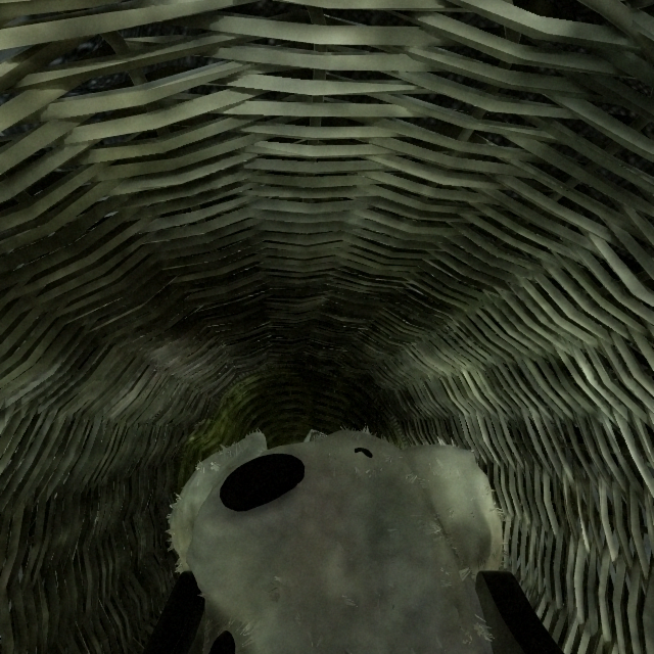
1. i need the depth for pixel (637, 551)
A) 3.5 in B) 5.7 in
B)
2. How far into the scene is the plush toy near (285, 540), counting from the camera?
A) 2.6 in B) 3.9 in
A)
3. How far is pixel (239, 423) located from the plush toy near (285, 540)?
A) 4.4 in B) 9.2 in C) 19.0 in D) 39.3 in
B)
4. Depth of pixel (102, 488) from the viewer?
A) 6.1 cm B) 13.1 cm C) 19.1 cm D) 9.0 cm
C)
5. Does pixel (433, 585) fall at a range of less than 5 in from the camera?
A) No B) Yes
B)
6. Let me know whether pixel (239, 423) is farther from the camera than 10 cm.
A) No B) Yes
B)
